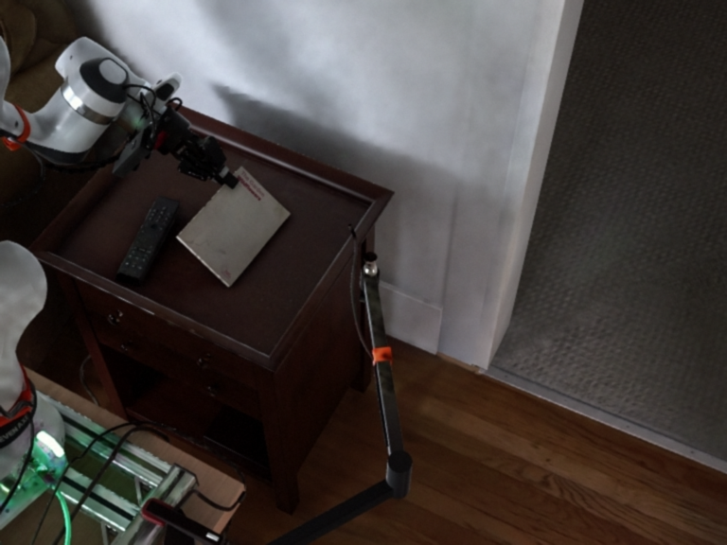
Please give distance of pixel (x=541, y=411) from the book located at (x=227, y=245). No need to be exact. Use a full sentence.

The estimated distance from the book located at (x=227, y=245) to pixel (x=541, y=411) is 1.0 metres.

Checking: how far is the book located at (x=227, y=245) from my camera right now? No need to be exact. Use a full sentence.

The distance between the lens and the book located at (x=227, y=245) is 1.7 metres.

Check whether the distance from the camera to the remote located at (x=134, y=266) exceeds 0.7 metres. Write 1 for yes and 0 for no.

1

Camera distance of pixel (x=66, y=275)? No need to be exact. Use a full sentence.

In this image, the depth of pixel (x=66, y=275) is roughly 1.8 metres.

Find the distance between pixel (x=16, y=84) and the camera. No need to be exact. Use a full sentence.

Pixel (x=16, y=84) lies at roughly 1.9 metres from the camera.

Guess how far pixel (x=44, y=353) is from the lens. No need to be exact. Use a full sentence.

Measured from the camera, pixel (x=44, y=353) is 2.3 metres away.

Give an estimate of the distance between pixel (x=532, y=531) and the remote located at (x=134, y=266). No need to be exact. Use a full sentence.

The 3D distance between pixel (x=532, y=531) and the remote located at (x=134, y=266) comes to 1.0 metres.

